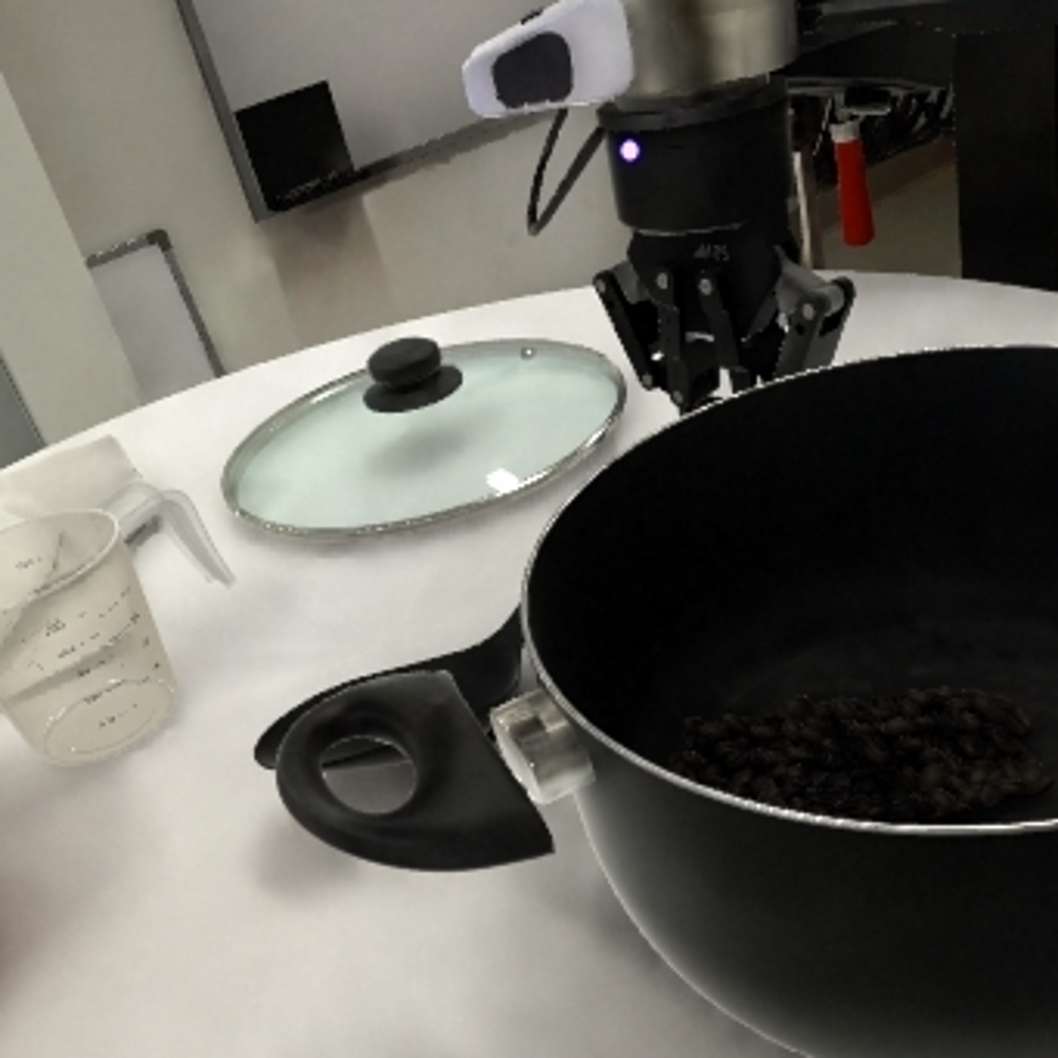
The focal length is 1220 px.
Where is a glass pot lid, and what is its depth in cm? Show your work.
Pixel: (442, 432)
Opposite edges: (220, 489), (623, 374)
Size in pixels = √((623 − 220)² + (489 − 374)²) = 419 px
Physical size ≈ 24.5 cm
Distance = focal length × physical size ÷ size in pixels = 1220 × 24.5 ÷ 419 = 71.3 cm
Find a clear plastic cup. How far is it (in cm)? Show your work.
Pixel: (69, 634)
Opposite edges: (4, 527), (176, 684)
Size in pixels = √((176 − 4)² + (684 − 527)²) = 233 px
Physical size ≈ 10.0 cm
Distance = focal length × physical size ÷ size in pixels = 1220 × 10.0 ÷ 233 = 52.4 cm
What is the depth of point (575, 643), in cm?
40.4
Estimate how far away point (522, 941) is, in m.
0.390
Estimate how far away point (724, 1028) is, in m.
0.347
